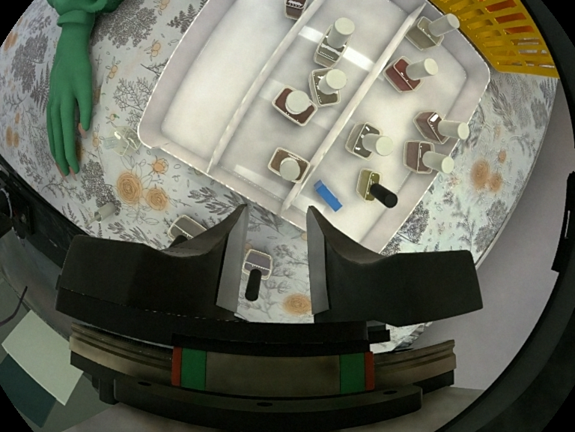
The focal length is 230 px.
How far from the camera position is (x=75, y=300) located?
27 millimetres

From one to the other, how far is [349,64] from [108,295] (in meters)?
0.24

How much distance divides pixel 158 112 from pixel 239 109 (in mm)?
88

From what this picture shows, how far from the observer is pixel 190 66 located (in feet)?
0.58

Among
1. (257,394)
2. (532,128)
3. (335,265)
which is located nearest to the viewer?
(257,394)

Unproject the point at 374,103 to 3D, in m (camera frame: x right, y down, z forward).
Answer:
(0.086, -0.110, 0.196)

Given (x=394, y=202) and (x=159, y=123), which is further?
(x=159, y=123)

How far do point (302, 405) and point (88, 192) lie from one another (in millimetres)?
342

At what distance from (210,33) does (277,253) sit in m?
0.25

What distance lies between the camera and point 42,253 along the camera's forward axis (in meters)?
0.27

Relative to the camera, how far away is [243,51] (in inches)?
6.93

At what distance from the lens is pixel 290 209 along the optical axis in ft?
0.77

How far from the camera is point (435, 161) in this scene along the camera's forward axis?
0.16 meters

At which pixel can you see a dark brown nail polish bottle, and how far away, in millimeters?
[430, 133], 183 millimeters

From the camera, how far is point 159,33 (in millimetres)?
162

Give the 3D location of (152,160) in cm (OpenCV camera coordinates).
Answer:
(-14.8, -6.0, 21.7)

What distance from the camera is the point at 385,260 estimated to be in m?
0.04
